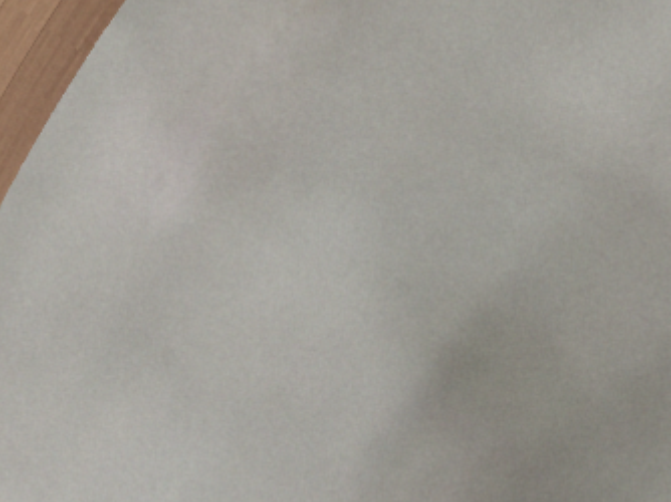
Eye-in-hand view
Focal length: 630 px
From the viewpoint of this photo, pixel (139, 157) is 0.33 m away.
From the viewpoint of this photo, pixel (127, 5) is 0.33 m away.
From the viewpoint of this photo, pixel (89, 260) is 0.34 m away.
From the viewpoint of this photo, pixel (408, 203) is 0.31 m away.
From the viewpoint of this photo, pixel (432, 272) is 0.31 m away.
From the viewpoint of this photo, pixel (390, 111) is 0.31 m away.
